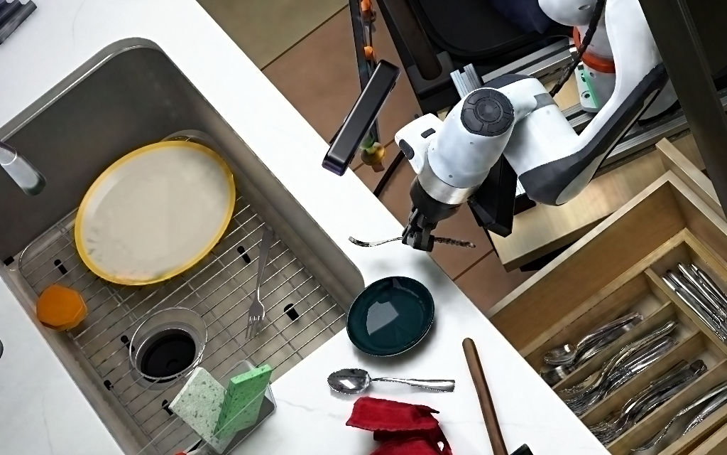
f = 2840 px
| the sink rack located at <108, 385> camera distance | 4.33 m |
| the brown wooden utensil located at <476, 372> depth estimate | 3.84 m |
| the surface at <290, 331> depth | 4.32 m |
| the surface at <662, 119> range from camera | 4.22 m |
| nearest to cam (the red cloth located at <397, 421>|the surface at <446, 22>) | The red cloth located at <397, 421> |
